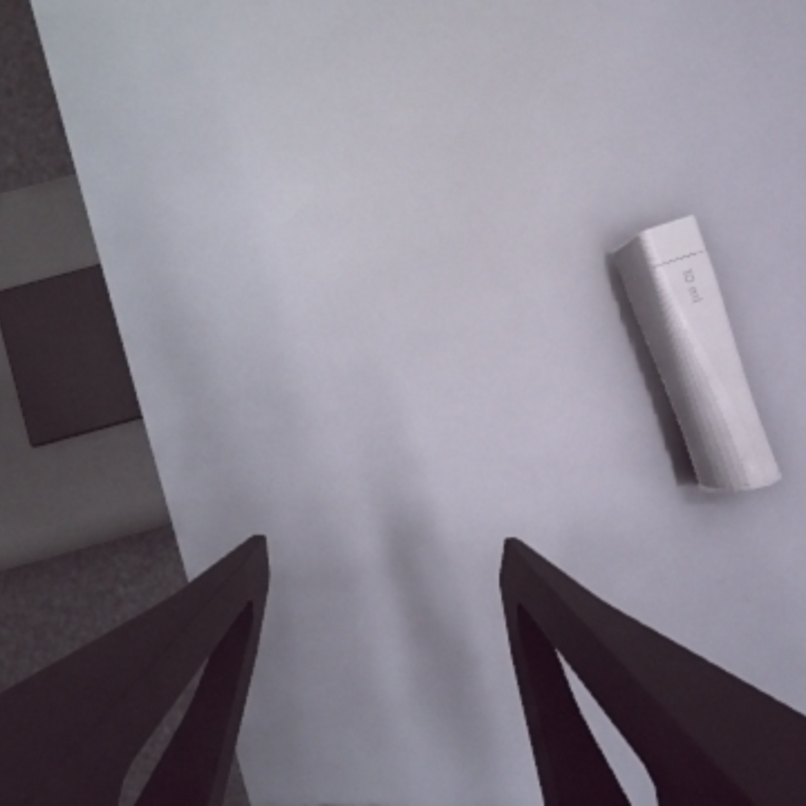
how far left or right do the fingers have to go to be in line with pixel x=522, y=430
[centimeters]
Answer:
Probably 4.9 cm to the right.
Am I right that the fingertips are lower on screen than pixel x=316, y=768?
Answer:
No.
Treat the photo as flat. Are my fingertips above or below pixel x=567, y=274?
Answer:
In the photo, the fingertips are below pixel x=567, y=274.
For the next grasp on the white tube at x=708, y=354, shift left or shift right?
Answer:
Easy: right.
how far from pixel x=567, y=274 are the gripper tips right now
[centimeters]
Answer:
Close to 11.9 cm.
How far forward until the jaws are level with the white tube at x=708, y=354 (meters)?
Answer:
About 0.051 m, forward only.
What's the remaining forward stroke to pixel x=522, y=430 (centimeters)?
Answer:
Looks like 5.9 cm.
